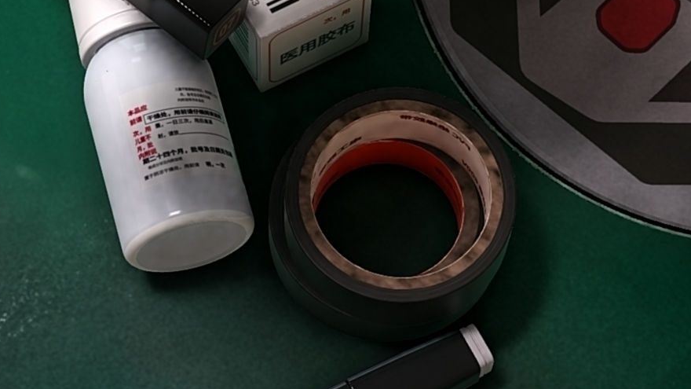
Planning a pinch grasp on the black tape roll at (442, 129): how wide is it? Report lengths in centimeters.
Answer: 5.9 cm
